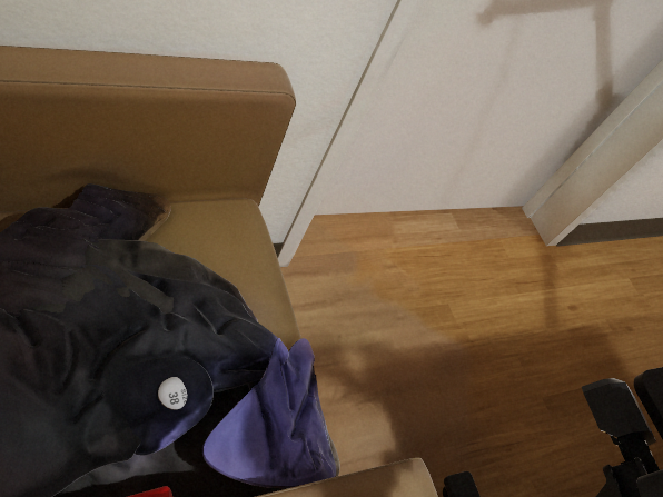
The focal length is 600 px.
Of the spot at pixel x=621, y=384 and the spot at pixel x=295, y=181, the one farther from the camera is the spot at pixel x=295, y=181.
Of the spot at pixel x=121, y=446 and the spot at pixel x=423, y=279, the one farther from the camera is the spot at pixel x=423, y=279.
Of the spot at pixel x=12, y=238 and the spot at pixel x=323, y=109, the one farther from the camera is the spot at pixel x=323, y=109.
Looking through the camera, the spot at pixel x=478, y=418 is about 156.6 cm away.
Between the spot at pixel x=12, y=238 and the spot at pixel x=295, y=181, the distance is 63.7 cm.
